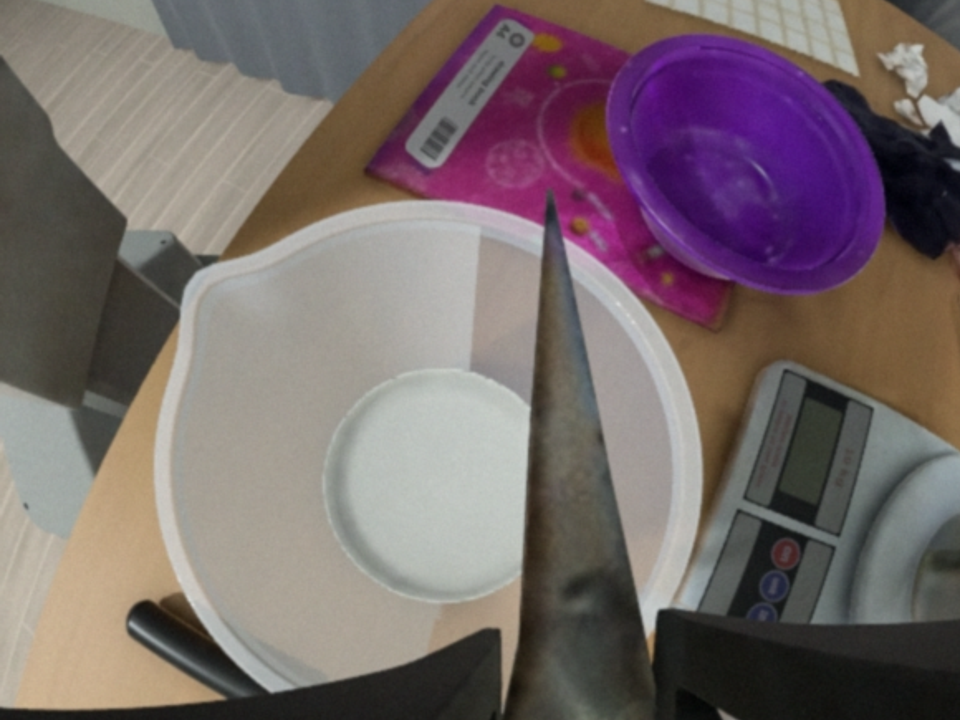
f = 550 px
what's the forward distance to the large empty purple bowl near <757, 164> from the fingertips along the gripper's axis
No need to be exact. Answer in a sentence. Answer: I'd say 23 cm.
From the wrist camera's point of view, how high or low is the large empty purple bowl near <757, 164> relative to the gripper's aim? No need to be exact. Answer in a sentence. Answer: Nudge it 16 cm up.
Is the large empty purple bowl near <757, 164> sitting left or right of the fingertips? Answer in a sentence. Answer: The answer is right.
